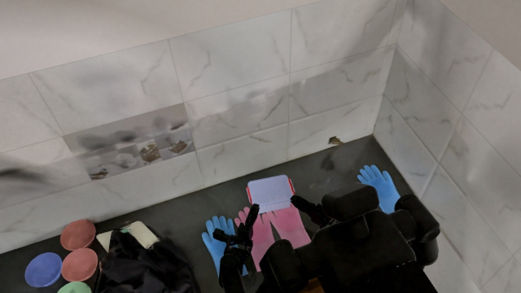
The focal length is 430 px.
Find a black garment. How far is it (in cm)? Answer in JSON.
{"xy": [186, 278], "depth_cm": 182.1}
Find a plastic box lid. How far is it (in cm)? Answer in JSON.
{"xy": [263, 194], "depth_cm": 195.8}
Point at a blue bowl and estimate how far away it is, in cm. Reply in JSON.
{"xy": [39, 266], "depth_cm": 187.8}
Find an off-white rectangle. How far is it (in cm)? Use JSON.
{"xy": [146, 236], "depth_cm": 194.9}
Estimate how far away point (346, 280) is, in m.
1.17
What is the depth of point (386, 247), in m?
1.22
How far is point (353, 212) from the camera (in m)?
1.22
